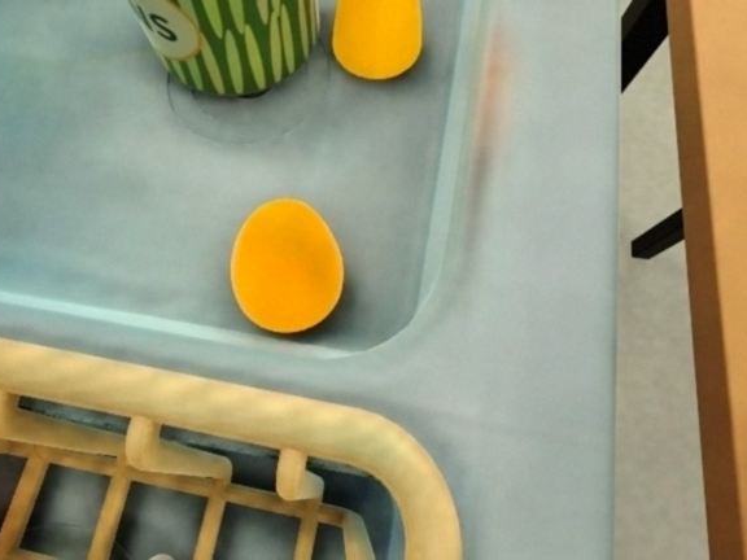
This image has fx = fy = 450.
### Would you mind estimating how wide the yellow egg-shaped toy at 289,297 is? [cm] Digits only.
3.0

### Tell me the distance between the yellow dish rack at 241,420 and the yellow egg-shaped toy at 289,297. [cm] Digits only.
4.9

